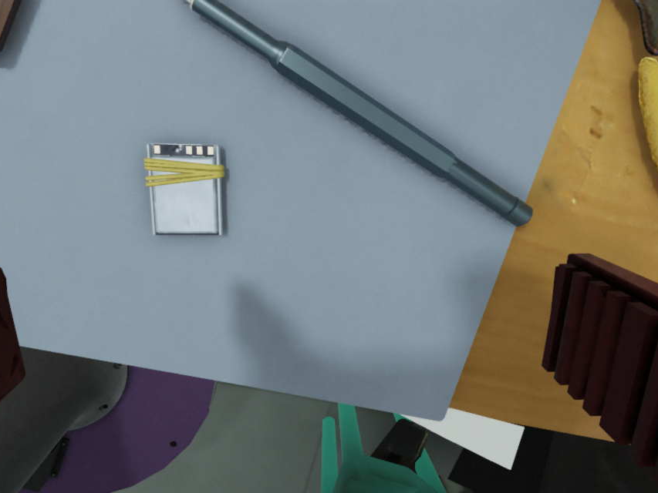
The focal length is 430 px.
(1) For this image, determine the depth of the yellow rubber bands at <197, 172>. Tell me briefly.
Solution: Around 14.2cm.
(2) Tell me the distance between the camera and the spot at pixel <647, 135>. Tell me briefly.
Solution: About 15.6cm from the camera.
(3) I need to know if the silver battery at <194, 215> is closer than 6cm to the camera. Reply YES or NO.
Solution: NO
